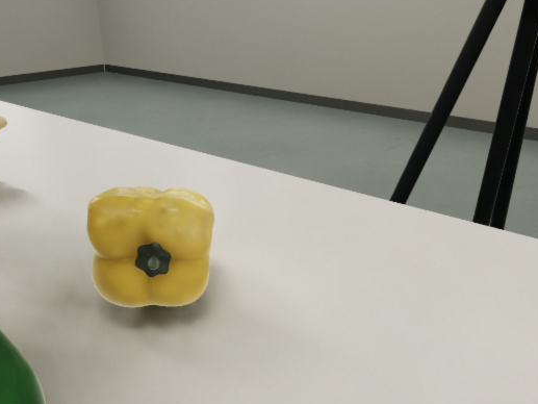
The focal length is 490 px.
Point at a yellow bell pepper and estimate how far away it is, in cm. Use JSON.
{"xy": [161, 263], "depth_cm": 24.3}
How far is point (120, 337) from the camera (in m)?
0.259
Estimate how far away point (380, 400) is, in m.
0.222
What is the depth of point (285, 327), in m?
0.269
